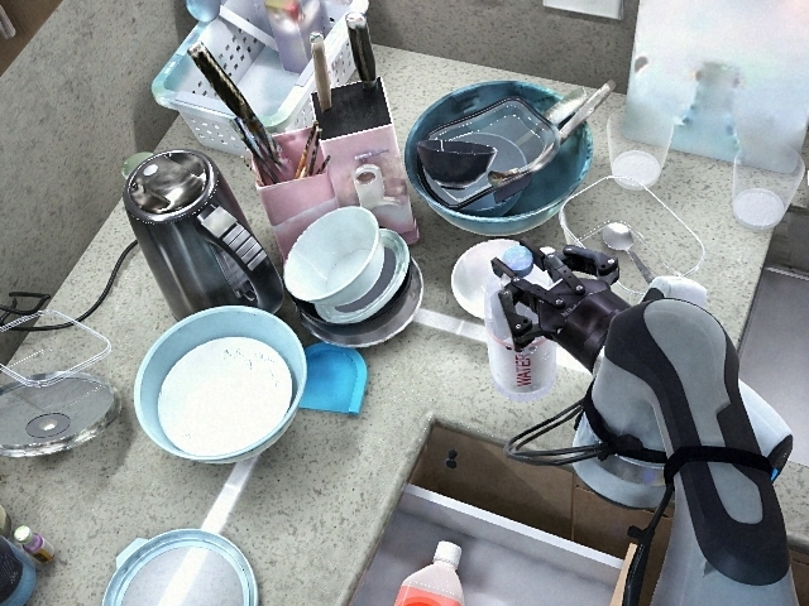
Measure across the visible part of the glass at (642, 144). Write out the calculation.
True size ≈ 9.4 cm
Opposite edges: (606, 132), (667, 152)
Size in pixels = √((667 − 606)² + (152 − 132)²) = 64 px
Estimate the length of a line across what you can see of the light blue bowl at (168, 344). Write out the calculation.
True size ≈ 21.9 cm
Opposite edges: (135, 384), (305, 384)
Size in pixels = 305 − 135 = 170 px
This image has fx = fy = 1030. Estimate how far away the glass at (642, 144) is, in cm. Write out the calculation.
Distance from the camera = focal length × true size ÷ size in pixels = 1030 × 9.4 ÷ 64 = 151.3 cm
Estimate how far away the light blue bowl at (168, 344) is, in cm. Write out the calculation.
Distance from the camera = focal length × true size ÷ size in pixels = 1030 × 21.9 ÷ 170 = 132.7 cm
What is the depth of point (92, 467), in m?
1.35
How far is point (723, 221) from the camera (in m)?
1.44
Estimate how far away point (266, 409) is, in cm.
134.8
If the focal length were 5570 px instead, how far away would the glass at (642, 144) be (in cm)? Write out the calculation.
Distance from the camera = focal length × true size ÷ size in pixels = 5570 × 9.4 ÷ 64 = 818.1 cm
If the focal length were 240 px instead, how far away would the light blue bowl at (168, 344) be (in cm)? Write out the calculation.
Distance from the camera = focal length × true size ÷ size in pixels = 240 × 21.9 ÷ 170 = 30.9 cm
